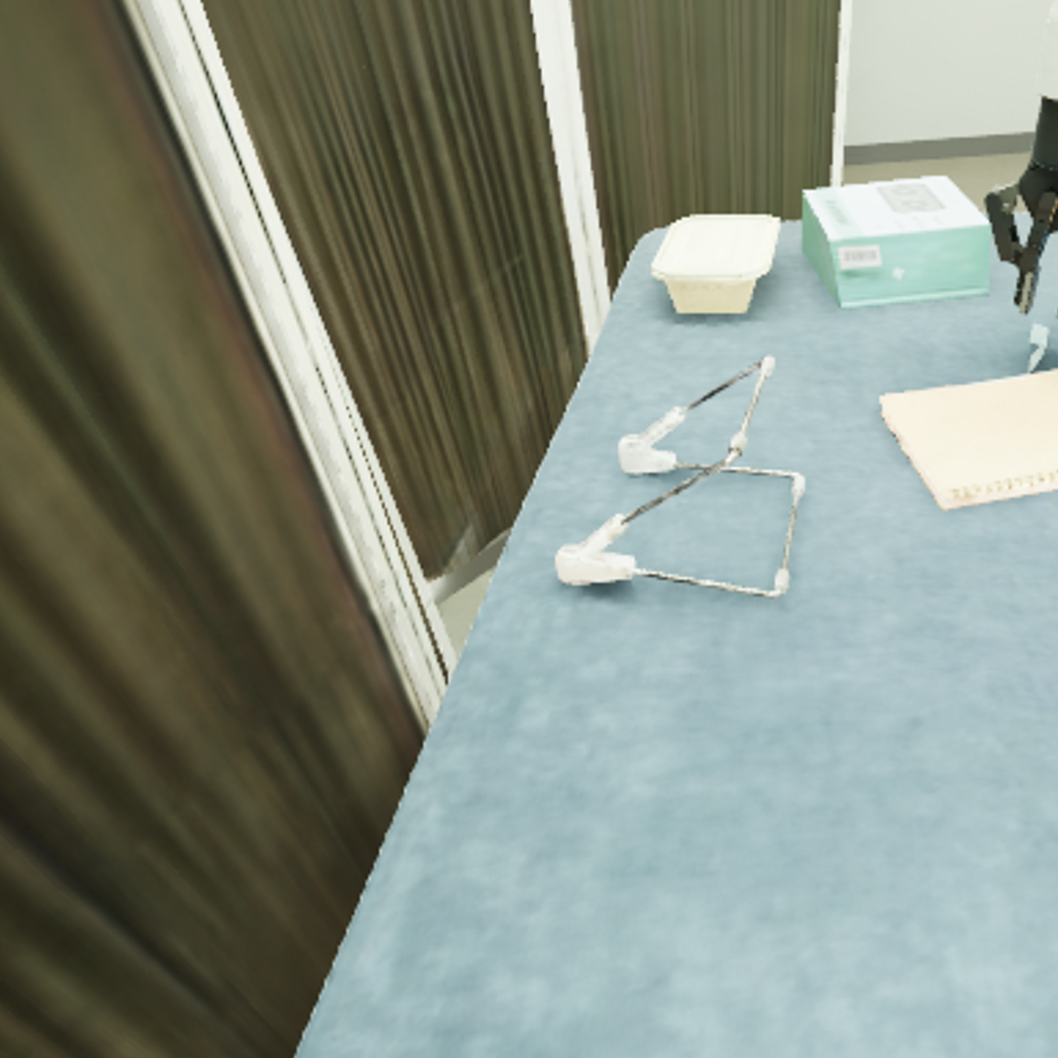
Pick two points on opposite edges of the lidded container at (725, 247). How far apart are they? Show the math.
True size ≈ 13.0 cm
Endpoints: (659, 247), (774, 247)
Apparent size = 774 - 659 = 115 px
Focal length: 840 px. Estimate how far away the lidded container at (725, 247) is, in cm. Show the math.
Depth = focal length * true size / apparent size = 840 * 13.0 / 115 = 95.0 cm
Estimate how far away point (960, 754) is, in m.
0.459
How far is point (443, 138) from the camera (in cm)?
112.2
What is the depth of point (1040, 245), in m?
0.700
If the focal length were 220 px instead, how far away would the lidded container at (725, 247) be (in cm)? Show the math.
Depth = focal length * true size / apparent size = 220 * 13.0 / 115 = 24.9 cm
